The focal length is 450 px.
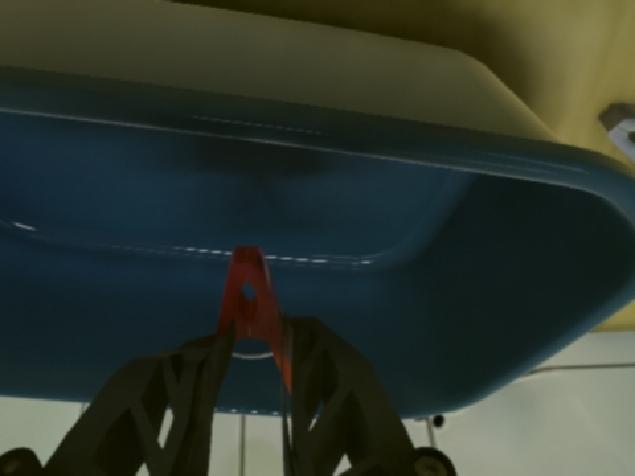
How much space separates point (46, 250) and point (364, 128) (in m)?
0.189

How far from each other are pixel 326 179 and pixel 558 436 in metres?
0.211

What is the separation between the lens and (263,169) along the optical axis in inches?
7.08

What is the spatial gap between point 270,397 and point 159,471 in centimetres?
12.4

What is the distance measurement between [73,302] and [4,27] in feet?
0.449

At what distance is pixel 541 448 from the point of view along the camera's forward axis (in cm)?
27.0

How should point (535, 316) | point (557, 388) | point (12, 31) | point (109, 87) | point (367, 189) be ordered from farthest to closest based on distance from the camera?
1. point (557, 388)
2. point (367, 189)
3. point (535, 316)
4. point (12, 31)
5. point (109, 87)

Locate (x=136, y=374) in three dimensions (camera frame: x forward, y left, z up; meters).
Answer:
(0.103, 0.042, -0.032)

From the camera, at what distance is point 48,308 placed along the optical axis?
195 millimetres

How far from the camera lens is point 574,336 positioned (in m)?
0.137

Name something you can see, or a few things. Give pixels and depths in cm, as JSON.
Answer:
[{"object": "grey clothespin", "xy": [633, 124], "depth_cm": 15.9}, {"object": "red clothespin", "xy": [259, 321], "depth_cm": 12.2}]

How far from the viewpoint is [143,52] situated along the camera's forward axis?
94 mm

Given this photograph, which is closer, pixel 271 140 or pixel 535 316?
pixel 271 140

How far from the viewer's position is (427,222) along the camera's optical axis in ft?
0.682

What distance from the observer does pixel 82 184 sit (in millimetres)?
183

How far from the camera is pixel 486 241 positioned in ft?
0.571

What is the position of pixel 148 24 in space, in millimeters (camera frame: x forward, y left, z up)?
(107, 41, 52)

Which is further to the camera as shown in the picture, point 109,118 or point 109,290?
point 109,290
